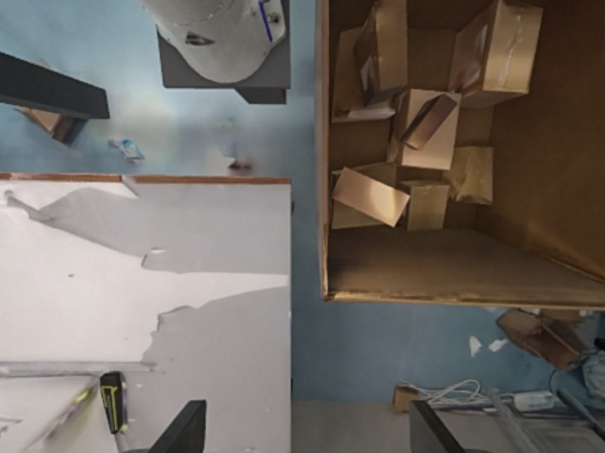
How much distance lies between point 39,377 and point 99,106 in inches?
39.03

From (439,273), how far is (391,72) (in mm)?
436

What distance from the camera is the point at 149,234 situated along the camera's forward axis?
0.495m

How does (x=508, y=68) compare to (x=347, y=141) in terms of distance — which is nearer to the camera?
(x=508, y=68)

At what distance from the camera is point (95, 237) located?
499mm

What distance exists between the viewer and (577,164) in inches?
22.74

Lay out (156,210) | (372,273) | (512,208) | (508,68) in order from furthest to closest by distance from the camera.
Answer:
(512,208)
(508,68)
(372,273)
(156,210)

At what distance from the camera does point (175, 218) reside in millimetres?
486

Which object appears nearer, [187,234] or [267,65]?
[267,65]

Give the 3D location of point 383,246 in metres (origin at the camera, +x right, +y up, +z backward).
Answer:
(0.222, -0.056, -0.721)

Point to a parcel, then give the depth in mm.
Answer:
(389,208), 659 mm

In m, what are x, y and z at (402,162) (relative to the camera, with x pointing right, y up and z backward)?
(0.293, 0.184, -0.774)

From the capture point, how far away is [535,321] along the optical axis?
1252 mm

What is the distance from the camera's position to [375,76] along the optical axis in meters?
0.600

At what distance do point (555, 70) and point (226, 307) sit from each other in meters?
0.942

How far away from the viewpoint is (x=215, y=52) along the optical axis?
1.136 feet

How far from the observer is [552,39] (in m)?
0.655

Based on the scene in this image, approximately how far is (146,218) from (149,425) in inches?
18.60
